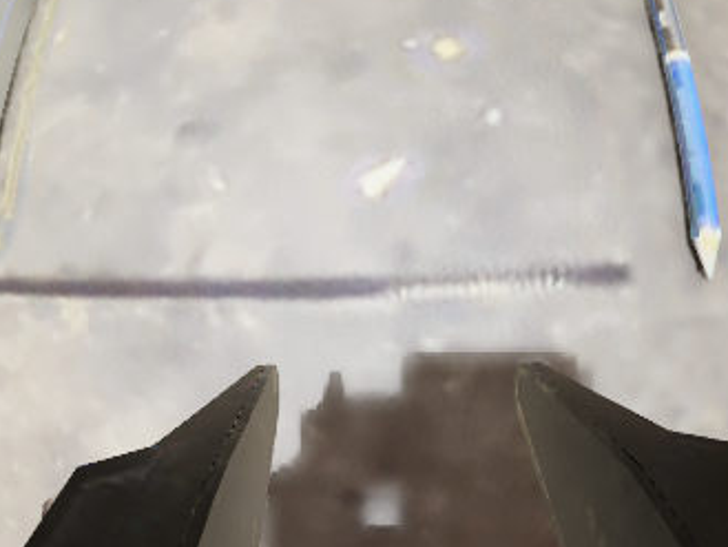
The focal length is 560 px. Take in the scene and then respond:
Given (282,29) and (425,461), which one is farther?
(282,29)

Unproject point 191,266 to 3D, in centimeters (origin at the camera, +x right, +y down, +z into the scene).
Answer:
(-4.6, -0.1, 14.3)

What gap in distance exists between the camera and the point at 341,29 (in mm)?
151

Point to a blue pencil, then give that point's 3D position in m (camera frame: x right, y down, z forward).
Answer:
(706, 211), at (0.090, -0.014, 0.126)

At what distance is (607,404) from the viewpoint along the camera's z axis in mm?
56

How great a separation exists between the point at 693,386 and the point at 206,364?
0.13m

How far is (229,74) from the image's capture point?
0.498ft

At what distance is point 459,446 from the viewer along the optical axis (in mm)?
131

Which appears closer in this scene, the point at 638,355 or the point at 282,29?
the point at 638,355

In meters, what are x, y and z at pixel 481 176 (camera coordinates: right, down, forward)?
(0.031, -0.025, 0.141)

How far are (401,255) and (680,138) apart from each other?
0.09m

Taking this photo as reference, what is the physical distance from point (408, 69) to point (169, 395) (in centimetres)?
11.0

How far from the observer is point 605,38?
0.14 m

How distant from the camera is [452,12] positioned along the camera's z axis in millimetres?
150

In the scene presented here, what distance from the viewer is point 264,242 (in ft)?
0.47

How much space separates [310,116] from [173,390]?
83 millimetres

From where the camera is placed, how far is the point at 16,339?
0.472ft
